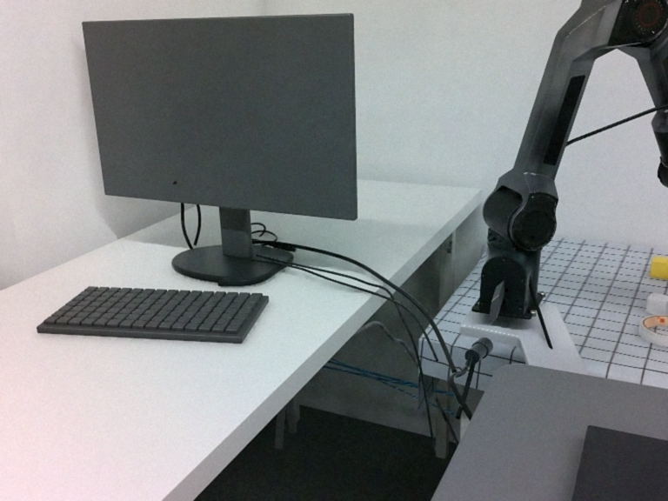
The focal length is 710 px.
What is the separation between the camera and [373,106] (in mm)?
1758

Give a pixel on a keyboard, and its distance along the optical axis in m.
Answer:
[167, 315], 1.003 m

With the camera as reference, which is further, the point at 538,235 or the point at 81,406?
the point at 538,235

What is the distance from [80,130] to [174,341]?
52.5cm

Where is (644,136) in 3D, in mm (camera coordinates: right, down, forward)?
(659, -240, 1503)

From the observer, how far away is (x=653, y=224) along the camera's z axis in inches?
60.99

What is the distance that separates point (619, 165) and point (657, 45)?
71.4 cm

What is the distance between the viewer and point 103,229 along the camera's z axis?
1362 mm

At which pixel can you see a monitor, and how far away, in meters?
(162, 83), 1.149 meters

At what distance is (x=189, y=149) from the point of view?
1165 millimetres

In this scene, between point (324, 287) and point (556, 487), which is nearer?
point (556, 487)

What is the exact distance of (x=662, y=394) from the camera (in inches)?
26.67

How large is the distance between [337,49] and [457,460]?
623mm

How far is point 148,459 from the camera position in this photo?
70.8cm

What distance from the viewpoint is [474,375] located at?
1.16 metres

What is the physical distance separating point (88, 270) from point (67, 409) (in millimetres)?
475

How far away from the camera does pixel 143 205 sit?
4.794 ft

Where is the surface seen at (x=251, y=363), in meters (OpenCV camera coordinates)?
(-0.104, 0.142, 0.894)
